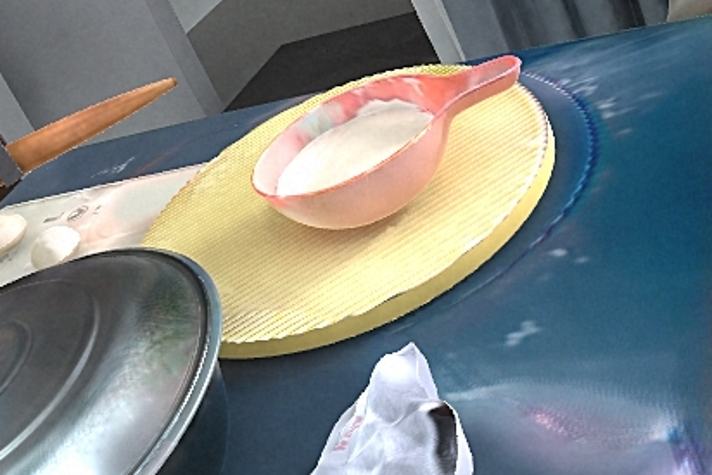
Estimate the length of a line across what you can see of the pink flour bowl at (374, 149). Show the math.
Real size ≈ 22.3 cm
Opposite edges: (274, 207), (520, 60)
Apparent size = √((520 − 274)² + (207 − 60)²) = 287 px
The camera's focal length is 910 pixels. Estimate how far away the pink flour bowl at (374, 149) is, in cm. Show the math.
Depth = focal length × real size ÷ apparent size = 910 × 22.3 ÷ 287 = 70.7 cm
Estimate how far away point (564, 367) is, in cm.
53.1
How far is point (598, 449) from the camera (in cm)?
46.8
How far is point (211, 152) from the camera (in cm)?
101.2
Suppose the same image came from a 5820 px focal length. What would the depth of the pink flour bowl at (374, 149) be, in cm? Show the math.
Depth = focal length × real size ÷ apparent size = 5820 × 22.3 ÷ 287 = 452.2 cm
